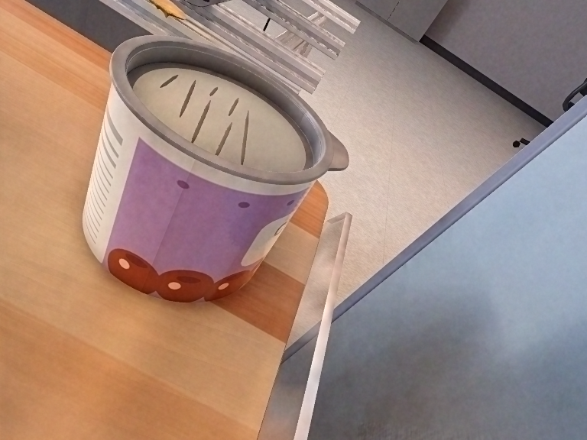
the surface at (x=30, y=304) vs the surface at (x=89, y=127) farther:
The surface at (x=89, y=127).
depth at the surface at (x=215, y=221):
0.095 m.
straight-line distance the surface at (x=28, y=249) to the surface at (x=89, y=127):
0.065 m.
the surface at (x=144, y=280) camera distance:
0.111 m.
